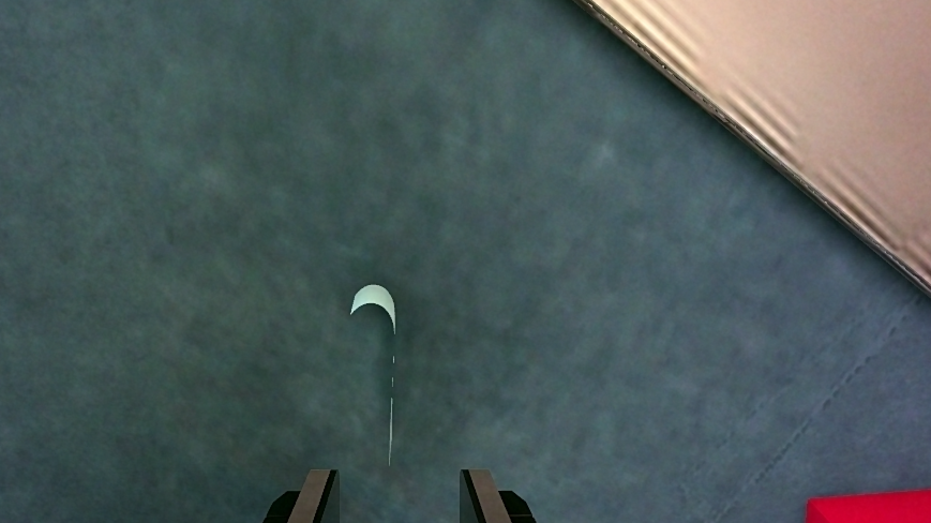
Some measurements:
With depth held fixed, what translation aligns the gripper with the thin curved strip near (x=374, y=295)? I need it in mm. left by 9 millimetres / up by 48 millimetres
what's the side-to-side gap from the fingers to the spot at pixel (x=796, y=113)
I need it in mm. right by 123 millimetres
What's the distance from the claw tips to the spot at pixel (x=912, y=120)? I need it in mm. approx. 194 millimetres
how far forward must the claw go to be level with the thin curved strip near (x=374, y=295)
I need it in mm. approx. 53 millimetres
